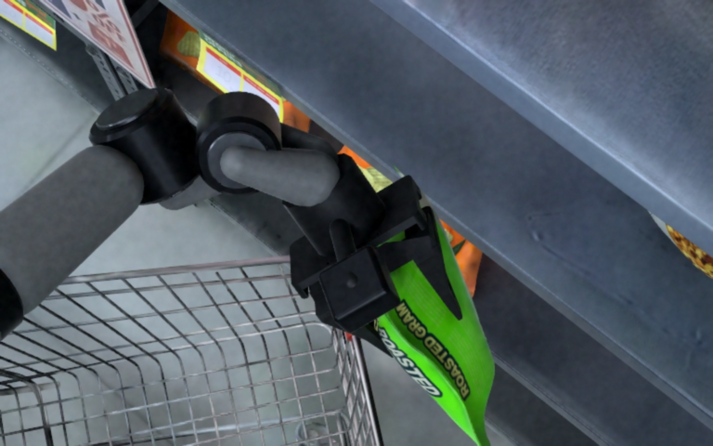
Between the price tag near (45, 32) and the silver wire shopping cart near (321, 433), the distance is 607 millimeters.
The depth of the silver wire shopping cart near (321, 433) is 2113 millimeters.
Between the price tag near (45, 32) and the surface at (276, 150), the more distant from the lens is the price tag near (45, 32).
